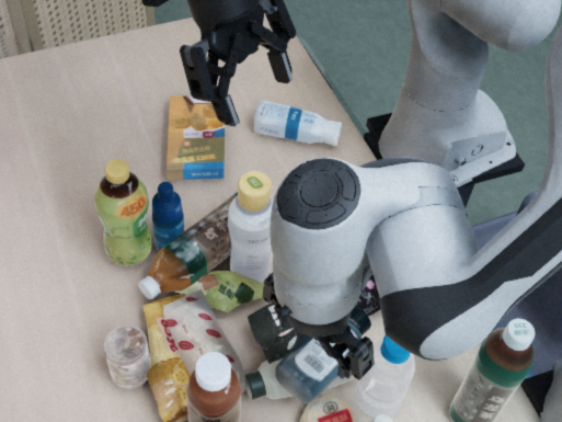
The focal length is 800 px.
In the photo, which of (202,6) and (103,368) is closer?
(202,6)

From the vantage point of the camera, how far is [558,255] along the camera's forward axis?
2.027 feet

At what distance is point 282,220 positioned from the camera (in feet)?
2.206

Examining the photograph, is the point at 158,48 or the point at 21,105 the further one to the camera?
the point at 158,48

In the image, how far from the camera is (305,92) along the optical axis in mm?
1395

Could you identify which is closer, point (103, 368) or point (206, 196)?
point (103, 368)

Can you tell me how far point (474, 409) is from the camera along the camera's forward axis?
97.9cm

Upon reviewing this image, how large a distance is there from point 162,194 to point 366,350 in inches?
14.86

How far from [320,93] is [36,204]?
0.513 metres

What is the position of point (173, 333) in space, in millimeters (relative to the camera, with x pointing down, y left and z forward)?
(160, 140, 1048)

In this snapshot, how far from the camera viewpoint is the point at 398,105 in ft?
4.058

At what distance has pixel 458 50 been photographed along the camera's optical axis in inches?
43.72

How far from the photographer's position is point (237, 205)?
1.028m

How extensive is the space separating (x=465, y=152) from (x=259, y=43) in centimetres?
50.2

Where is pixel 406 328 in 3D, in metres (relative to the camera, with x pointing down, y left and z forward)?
(0.096, -0.103, 0.661)

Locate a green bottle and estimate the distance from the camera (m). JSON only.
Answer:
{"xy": [113, 206], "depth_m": 1.043}

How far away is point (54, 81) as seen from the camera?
1.375 meters

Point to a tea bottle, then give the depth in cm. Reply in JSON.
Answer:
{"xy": [480, 387], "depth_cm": 94.0}

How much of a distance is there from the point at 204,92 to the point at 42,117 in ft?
1.919
